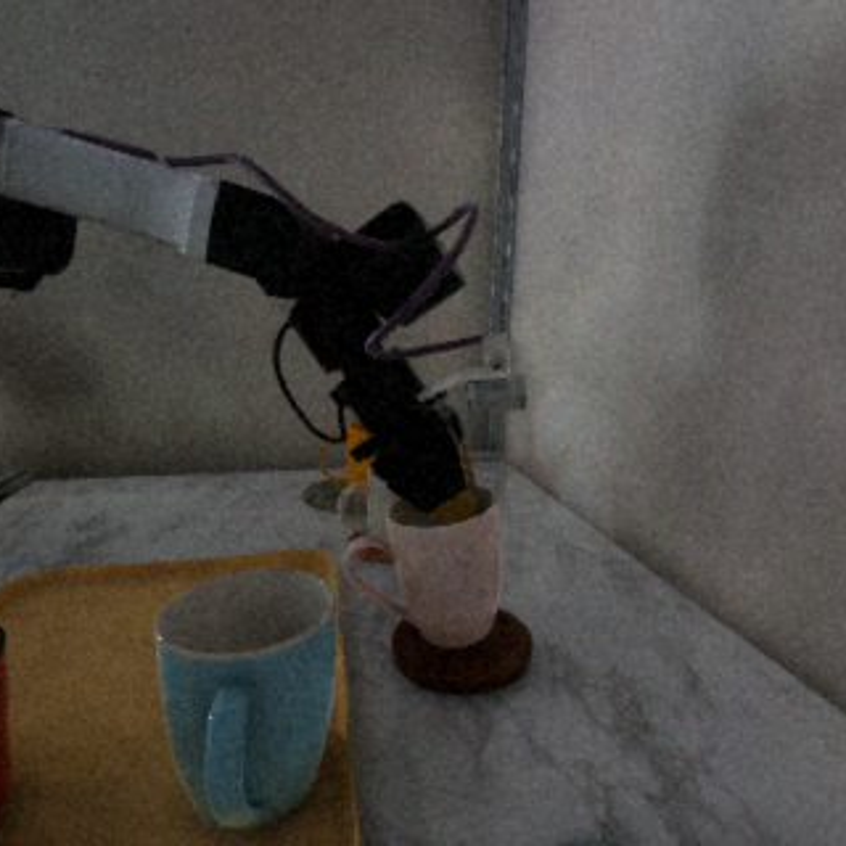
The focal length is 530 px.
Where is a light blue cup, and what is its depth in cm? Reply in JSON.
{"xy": [263, 760], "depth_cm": 24.4}
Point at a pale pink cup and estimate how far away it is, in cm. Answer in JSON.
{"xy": [466, 585], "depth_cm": 36.4}
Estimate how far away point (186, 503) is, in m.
0.705
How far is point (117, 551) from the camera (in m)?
0.559
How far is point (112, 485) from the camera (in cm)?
76.2
